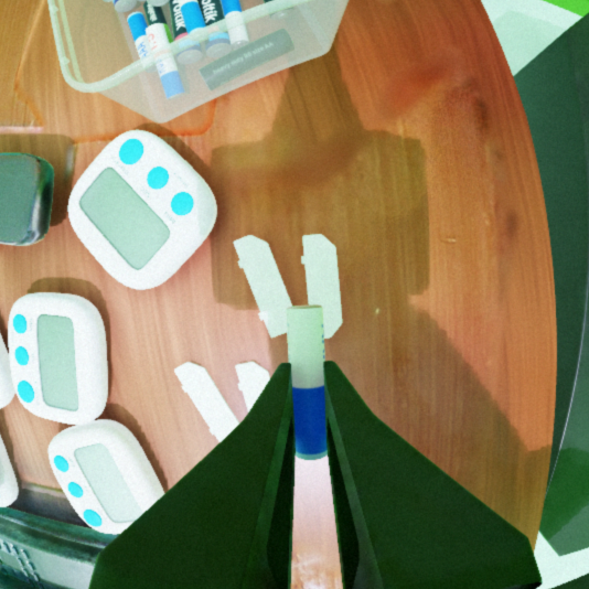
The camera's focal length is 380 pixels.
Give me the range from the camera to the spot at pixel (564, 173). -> around 11.2 inches
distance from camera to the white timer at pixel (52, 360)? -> around 7.0 inches
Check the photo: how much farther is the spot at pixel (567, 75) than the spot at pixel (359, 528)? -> around 8.1 inches
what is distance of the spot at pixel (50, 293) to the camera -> around 7.1 inches
